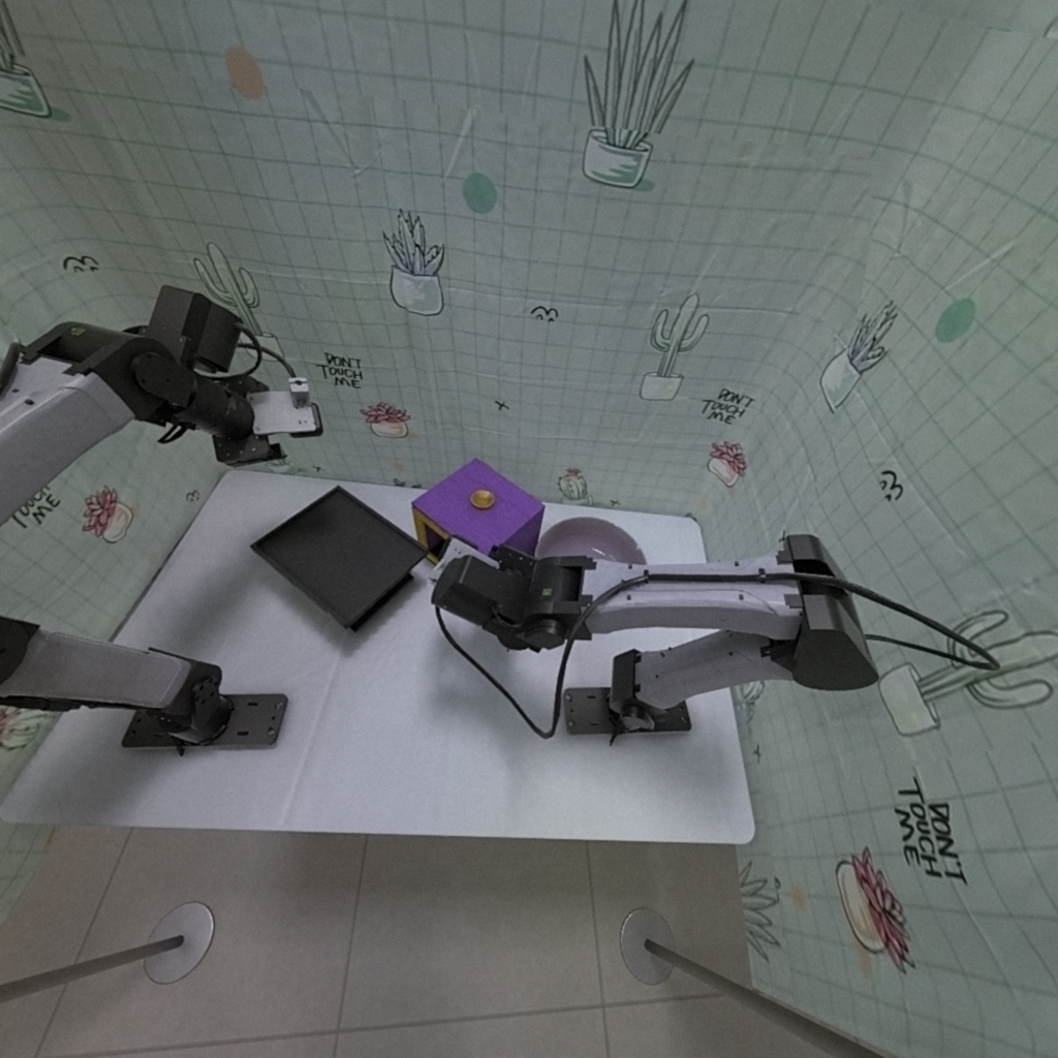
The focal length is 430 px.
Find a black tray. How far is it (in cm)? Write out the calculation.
Pixel: (319, 563)
Edge pixels: (297, 513), (394, 596)
Size in pixels = √((394 − 297)² + (596 − 513)²) = 128 px
Real size ≈ 21.8 cm
Distance from the camera = focal length × real size / size in pixels = 430 × 21.8 / 128 = 73.2 cm
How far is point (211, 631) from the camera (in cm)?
70.6
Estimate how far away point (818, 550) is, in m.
0.36
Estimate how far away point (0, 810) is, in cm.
54.4
